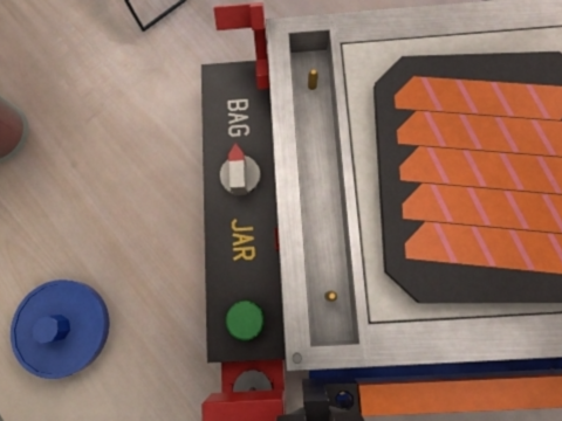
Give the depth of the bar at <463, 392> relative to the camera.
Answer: 9.0 in
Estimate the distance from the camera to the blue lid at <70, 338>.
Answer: 11.8 in
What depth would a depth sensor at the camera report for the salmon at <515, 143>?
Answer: 9.3 in
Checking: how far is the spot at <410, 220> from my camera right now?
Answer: 9.0 in
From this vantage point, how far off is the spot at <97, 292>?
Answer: 12.3 in
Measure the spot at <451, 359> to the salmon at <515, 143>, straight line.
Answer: 5.0 in
